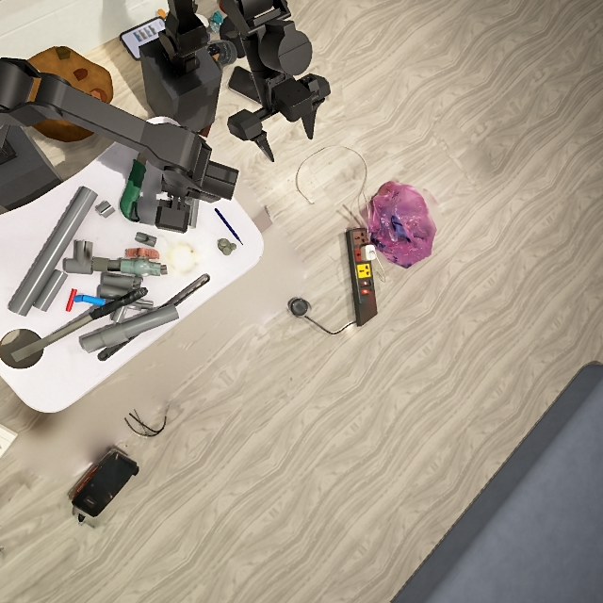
I want to know how far the pipe valve @ (104,264) is from the black power strip @ (358,280).
A: 65.8 in
B: 13.6 in
C: 29.9 in
D: 144.7 in
C
Give me the depth of the pipe valve @ (104,264).
A: 77.3 in
B: 37.6 in
B
From the camera, how far is the black rectangular box @ (94,496)?
A: 352.7 in
B: 46.2 in
C: 91.0 in
D: 179.2 in
B
Tell me the distance from the viewpoint to the black power strip @ (358,280).
A: 55.4 in
B: 86.8 in
C: 213.4 in
D: 136.1 in
A
distance camera the pink plastic bag @ (407,230)
A: 54.5 in
B: 103.2 in
A
Tell me how far into the scene point (54,53) sits, measured from the camera.
A: 10.5 in
B: 45.3 in
C: 21.8 in
B
camera to the short grey pipe @ (57,274) distance pls
A: 7.8 in
B: 3.6 in
C: 16.9 in
D: 36.8 in
D
